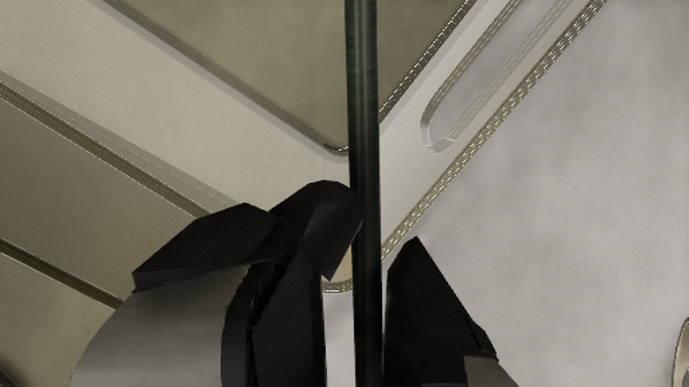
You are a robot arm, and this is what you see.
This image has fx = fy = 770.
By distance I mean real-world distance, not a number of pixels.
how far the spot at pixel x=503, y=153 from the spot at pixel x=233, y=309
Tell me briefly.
Looks like 17.0 cm.
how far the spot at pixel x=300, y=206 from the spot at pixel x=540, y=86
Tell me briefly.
Looks like 15.3 cm.
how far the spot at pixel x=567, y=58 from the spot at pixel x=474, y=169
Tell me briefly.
Looks like 4.4 cm.
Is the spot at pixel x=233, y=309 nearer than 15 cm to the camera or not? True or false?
true
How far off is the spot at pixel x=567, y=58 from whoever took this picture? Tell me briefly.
22.8 cm.
